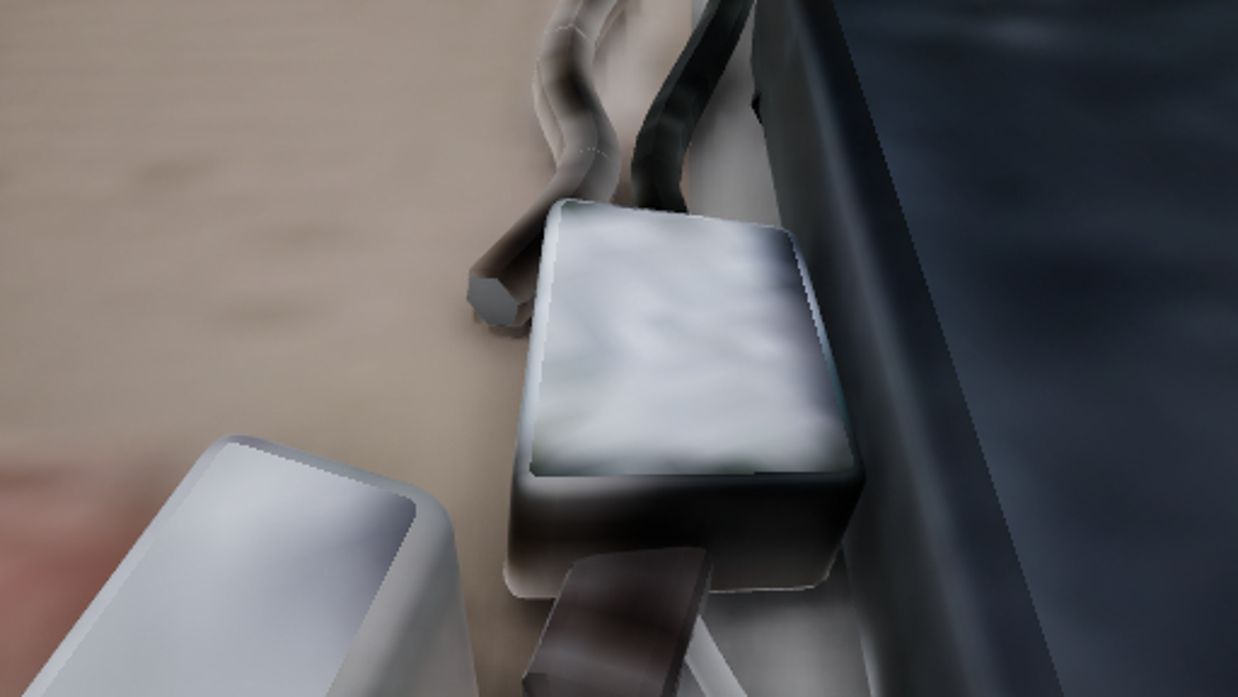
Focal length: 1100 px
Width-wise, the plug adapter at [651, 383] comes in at 4.0 cm.
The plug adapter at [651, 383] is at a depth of 13.3 cm.
